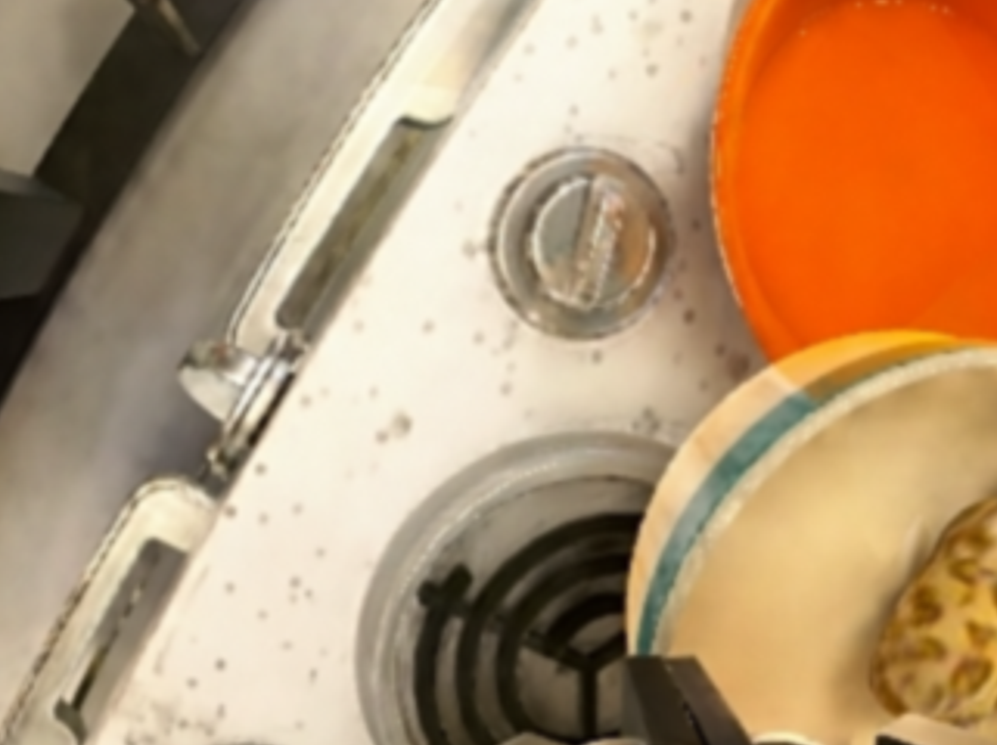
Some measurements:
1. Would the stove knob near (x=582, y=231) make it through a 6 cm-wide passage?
yes
